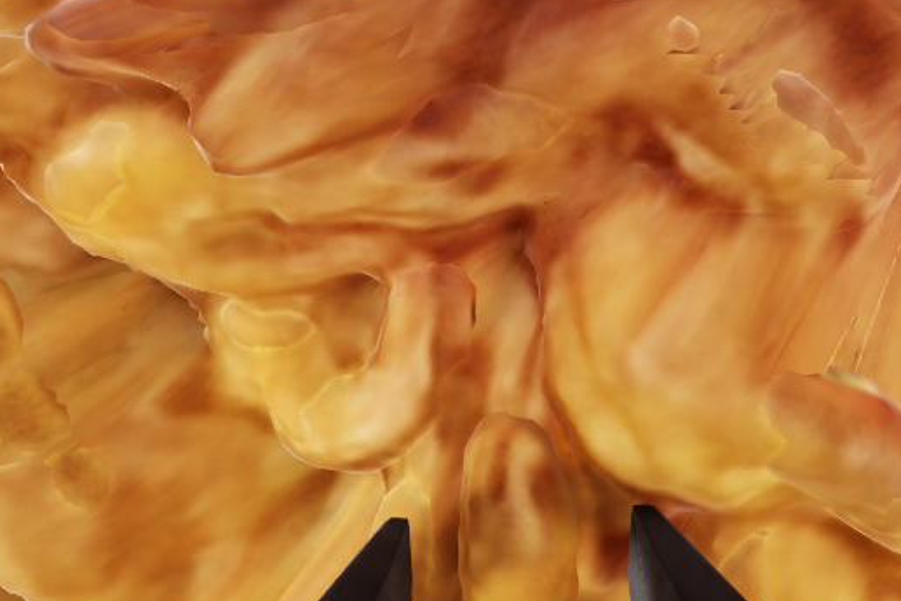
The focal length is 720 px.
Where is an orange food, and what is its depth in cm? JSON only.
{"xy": [508, 558], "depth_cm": 10.2}
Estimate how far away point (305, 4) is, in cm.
10.1
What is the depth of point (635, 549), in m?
0.100
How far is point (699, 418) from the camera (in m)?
0.097
